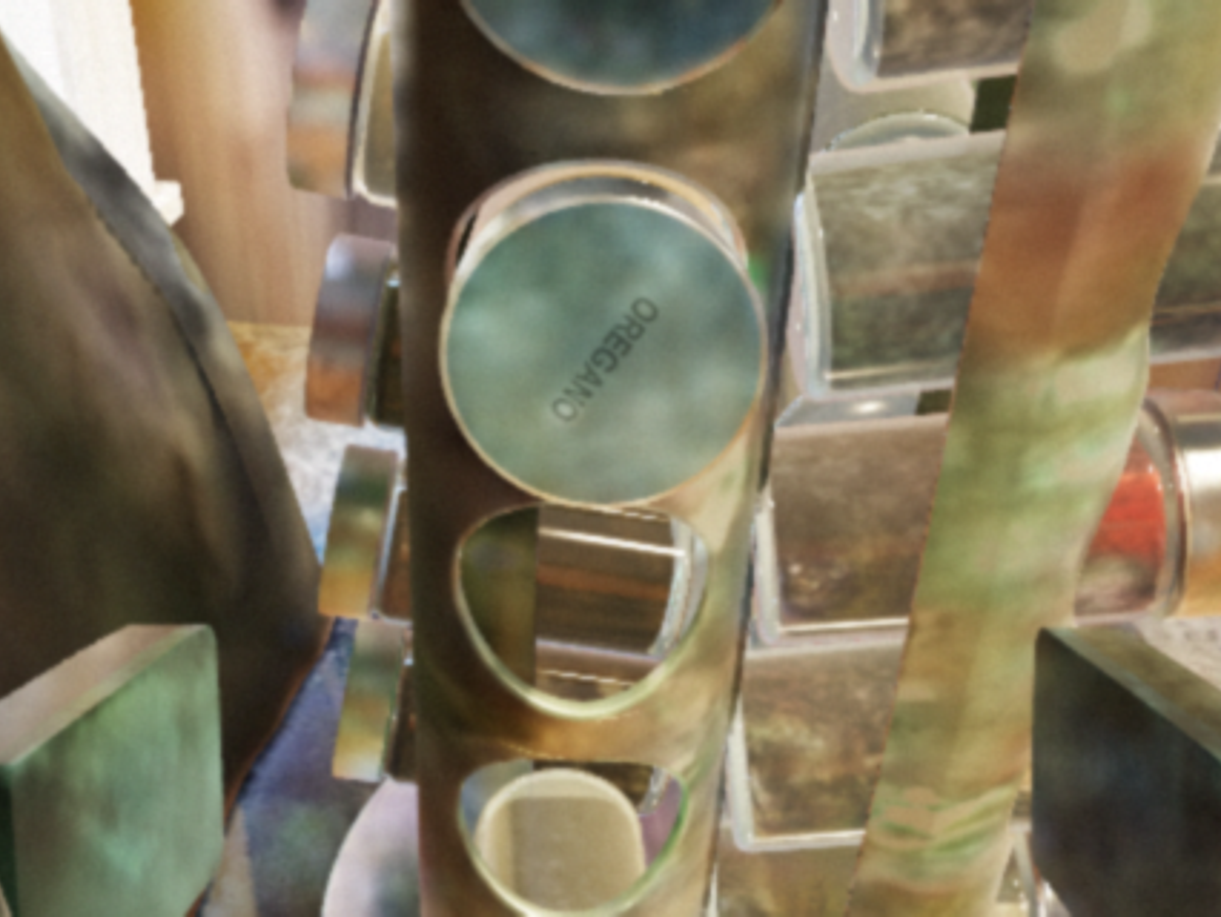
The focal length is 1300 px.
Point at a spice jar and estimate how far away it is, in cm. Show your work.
Pixel: (591, 399)
Edge pixels: (603, 166), (603, 509)
Size in the image = 509 - 166 = 343 px
Actual size ≈ 4.7 cm
Depth = focal length * actual size / size in the image = 1300 * 4.7 / 343 = 17.8 cm
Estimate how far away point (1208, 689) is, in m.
0.093
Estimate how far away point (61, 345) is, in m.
0.450
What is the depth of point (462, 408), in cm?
17.6
